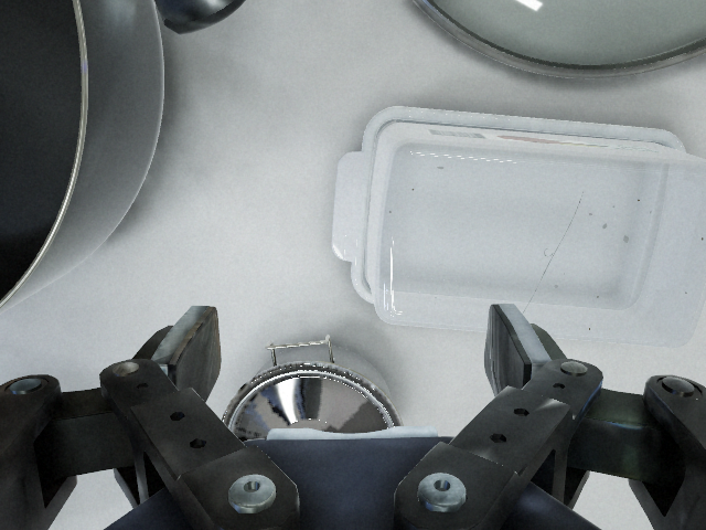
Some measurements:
1. Tell me whether the surface at (x=305, y=40) is closer to the camera than the surface at (x=466, y=388).
yes
2. Estimate the distance from the camera to the surface at (x=339, y=294). [millimeters]
approx. 322 mm
3. Could you estimate how far the surface at (x=152, y=219) is from the camera in millimeters?
approx. 314 mm
4. The white rectangular container at (x=348, y=169) closer than 500 mm to the lens?
yes
5. Depth reading at the small pot at (x=321, y=356) in millimeters?
approx. 312 mm
6. At what distance from the camera does the surface at (x=484, y=53) appear in millimeters?
approx. 280 mm
7. Can you tell how far the surface at (x=281, y=349) is from the camera in millimeters?
approx. 332 mm
8. Distance, the small pot at (x=321, y=356) to the white rectangular container at (x=348, y=169) in millimeters?
approx. 102 mm
